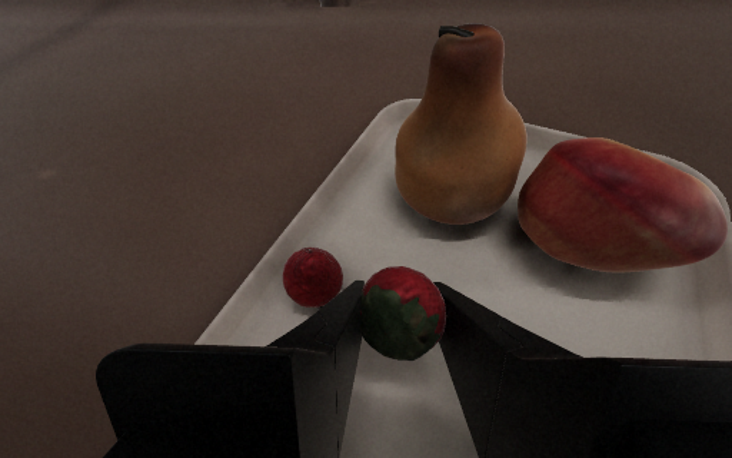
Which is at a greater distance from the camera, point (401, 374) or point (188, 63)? point (188, 63)
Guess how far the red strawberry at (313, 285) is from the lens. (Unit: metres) roughly 0.119 m
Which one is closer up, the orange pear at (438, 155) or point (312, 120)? the orange pear at (438, 155)
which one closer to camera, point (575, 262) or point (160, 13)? point (575, 262)
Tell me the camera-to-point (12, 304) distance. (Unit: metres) roughly 0.159 m
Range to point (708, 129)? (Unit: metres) roughly 0.197 m
